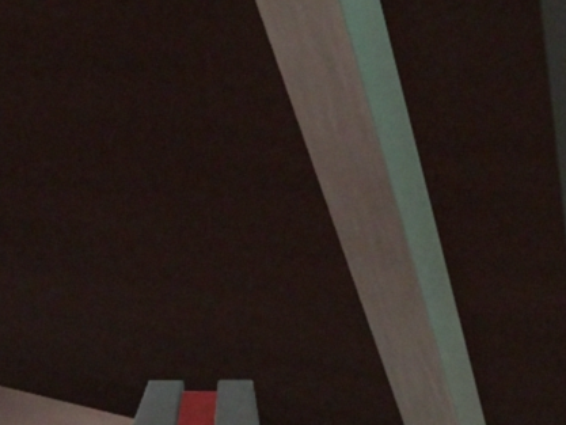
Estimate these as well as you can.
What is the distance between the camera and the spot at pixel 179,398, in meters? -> Maybe 0.125 meters.
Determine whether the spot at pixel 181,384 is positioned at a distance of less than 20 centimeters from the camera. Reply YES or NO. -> YES
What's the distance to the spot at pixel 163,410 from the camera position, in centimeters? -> The spot at pixel 163,410 sits about 12.1 centimeters away.
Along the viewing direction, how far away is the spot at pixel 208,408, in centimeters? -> I'd estimate 12.4 centimeters.
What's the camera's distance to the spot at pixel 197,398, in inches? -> I'd estimate 5.0 inches.
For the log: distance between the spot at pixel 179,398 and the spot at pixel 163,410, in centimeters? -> roughly 0.4 centimeters
